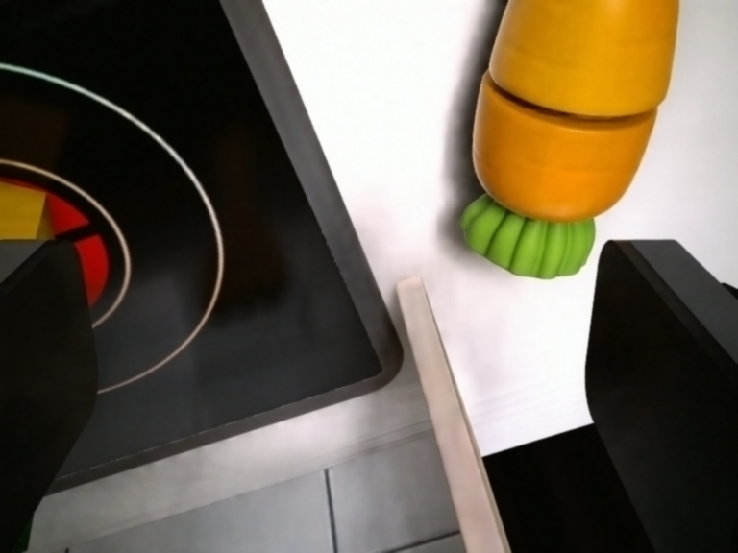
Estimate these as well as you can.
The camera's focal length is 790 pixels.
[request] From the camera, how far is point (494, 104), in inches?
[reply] about 6.4 inches
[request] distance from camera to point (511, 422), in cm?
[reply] about 28.0 centimetres
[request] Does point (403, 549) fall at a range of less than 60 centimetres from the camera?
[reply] yes
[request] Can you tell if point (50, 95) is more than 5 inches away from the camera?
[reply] yes
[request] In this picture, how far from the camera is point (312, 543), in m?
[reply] about 0.261 metres
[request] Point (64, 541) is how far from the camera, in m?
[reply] about 0.285 metres
